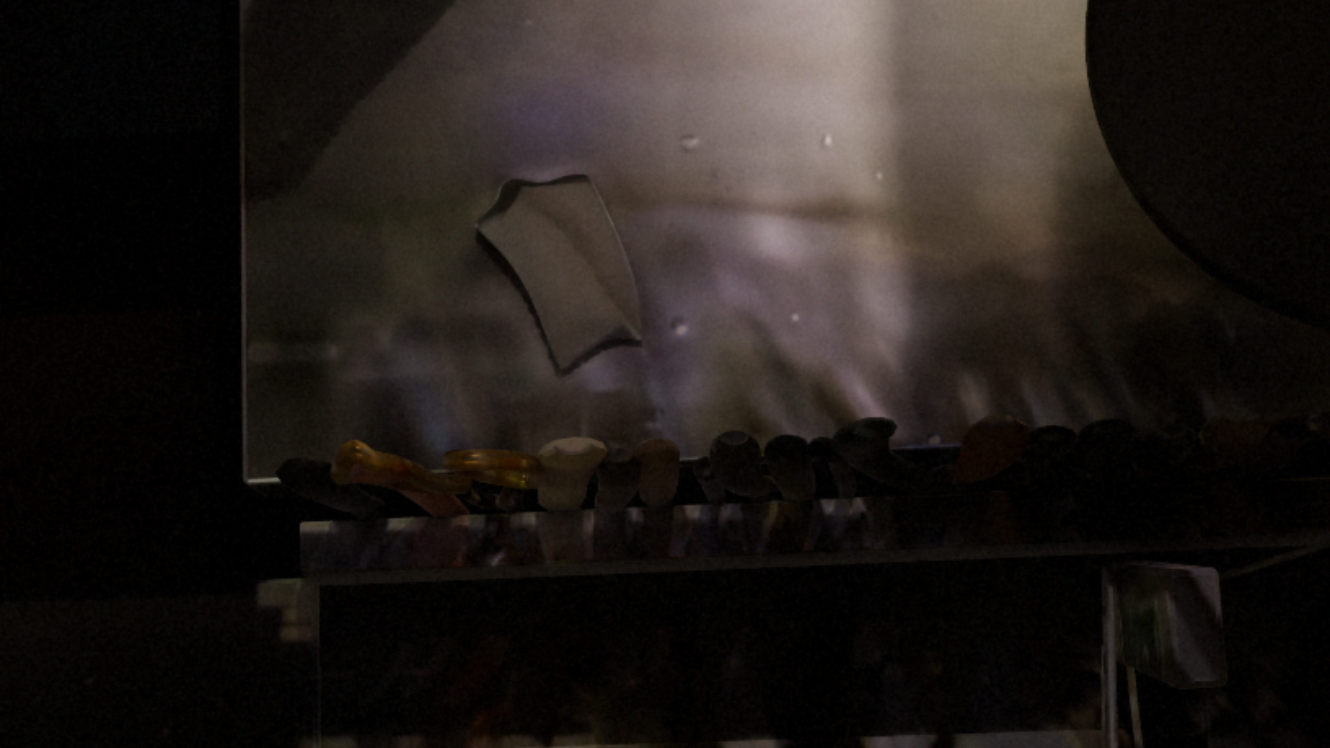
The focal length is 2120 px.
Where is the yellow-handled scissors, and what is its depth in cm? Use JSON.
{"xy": [489, 465], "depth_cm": 103.2}
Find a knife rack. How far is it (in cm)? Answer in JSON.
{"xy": [944, 523], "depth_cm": 112.5}
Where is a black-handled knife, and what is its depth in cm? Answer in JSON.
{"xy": [739, 447], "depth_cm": 101.5}
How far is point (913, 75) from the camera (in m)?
1.161
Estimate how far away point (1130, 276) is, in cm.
113.1
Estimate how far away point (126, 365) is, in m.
1.976
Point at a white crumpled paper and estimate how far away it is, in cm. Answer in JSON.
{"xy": [577, 269], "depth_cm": 115.9}
